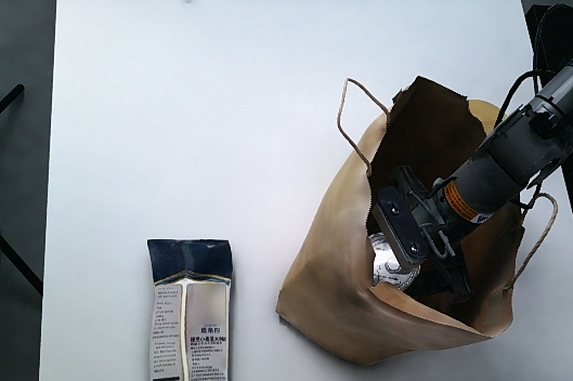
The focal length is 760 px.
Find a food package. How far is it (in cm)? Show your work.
Location: (195, 328)
Endpoints: (152, 313), (228, 313)
Span in pixels = 228 - 152 = 76 px
Actual span ≈ 8.6 cm
Depth = focal length · actual span / span in pixels = 760 · 8.6 / 76 = 86.0 cm
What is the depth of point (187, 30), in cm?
106.9
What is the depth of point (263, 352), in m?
0.909
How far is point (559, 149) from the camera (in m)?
0.690
